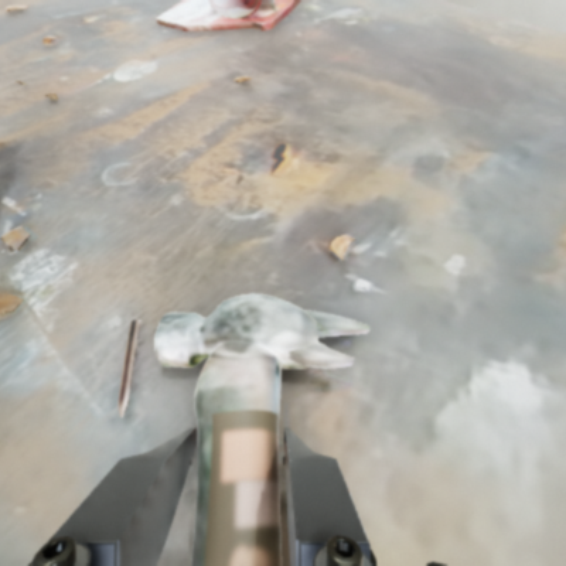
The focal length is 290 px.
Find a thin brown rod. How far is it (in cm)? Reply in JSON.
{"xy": [122, 398], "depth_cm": 13.0}
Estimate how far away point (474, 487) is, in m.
0.116
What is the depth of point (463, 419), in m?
0.129
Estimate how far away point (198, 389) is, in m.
0.102
